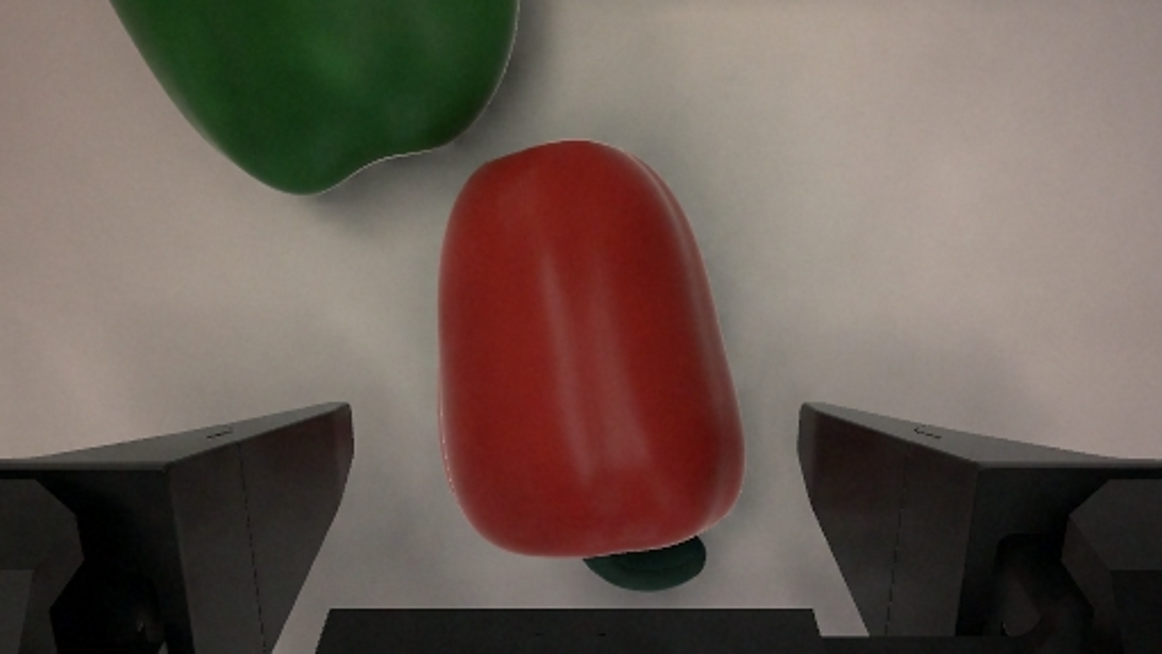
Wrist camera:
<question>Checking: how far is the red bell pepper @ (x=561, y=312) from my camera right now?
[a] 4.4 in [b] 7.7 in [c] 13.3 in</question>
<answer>[b] 7.7 in</answer>
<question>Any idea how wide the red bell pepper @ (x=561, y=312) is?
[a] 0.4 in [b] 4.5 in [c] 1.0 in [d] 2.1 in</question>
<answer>[d] 2.1 in</answer>
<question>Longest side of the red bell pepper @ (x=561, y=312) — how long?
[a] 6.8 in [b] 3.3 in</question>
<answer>[b] 3.3 in</answer>
